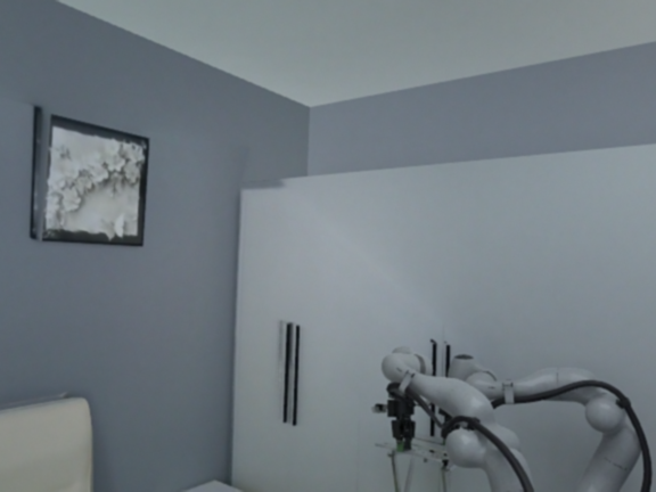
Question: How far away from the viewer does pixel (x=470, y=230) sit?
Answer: 2.32 m

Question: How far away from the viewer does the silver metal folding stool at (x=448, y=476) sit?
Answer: 2.01 m

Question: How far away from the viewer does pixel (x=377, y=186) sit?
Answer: 2.59 m

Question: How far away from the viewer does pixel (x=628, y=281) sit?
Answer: 1.99 m

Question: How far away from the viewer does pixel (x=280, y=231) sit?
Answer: 2.92 m

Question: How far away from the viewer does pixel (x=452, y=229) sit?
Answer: 2.37 m

